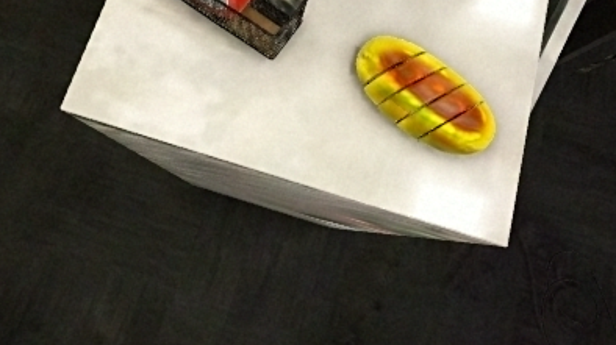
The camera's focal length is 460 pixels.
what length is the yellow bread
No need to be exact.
16 cm
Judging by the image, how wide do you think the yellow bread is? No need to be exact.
7 cm
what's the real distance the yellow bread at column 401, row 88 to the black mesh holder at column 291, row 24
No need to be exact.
12 cm
